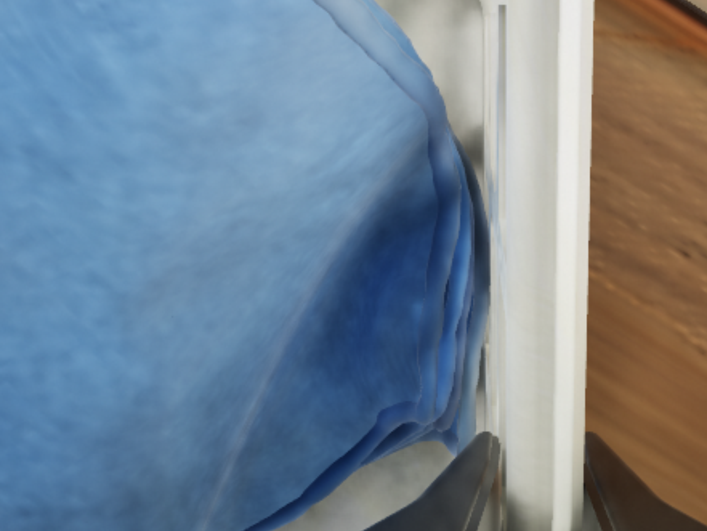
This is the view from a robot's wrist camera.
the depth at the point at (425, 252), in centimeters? 16.2 centimeters
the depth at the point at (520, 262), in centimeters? 11.7 centimeters
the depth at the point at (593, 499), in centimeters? 12.0 centimeters
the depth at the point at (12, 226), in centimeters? 12.2 centimeters
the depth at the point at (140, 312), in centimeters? 13.1 centimeters
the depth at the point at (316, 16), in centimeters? 10.9 centimeters
